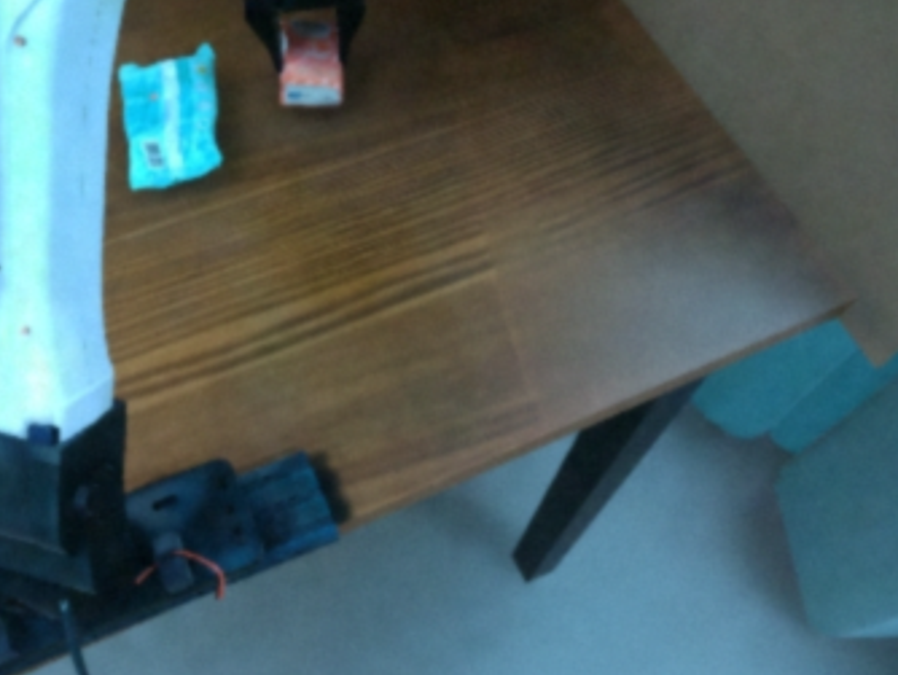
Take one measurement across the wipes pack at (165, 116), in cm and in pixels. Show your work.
Real size ≈ 7.5 cm
Opposite edges: (124, 121), (217, 112)
Size in pixels = √((217 - 124)² + (121 - 112)²) = 93 px
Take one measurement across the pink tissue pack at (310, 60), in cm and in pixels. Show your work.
Real size ≈ 7.3 cm
Opposite edges: (310, 19), (310, 106)
Size in pixels = 106 - 19 = 87 px
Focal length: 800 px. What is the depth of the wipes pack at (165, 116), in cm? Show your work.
Distance = focal length · real size / size in pixels = 800 · 7.5 / 93 = 64.5 cm
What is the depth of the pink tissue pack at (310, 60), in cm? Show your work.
Distance = focal length · real size / size in pixels = 800 · 7.3 / 87 = 67.1 cm
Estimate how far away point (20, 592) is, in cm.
39.9
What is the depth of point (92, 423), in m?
0.358
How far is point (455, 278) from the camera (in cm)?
59.3
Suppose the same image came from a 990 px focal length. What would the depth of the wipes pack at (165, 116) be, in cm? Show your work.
Distance = focal length · real size / size in pixels = 990 · 7.5 / 93 = 79.8 cm
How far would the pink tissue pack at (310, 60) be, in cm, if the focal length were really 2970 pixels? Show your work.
Distance = focal length · real size / size in pixels = 2970 · 7.3 / 87 = 249.2 cm
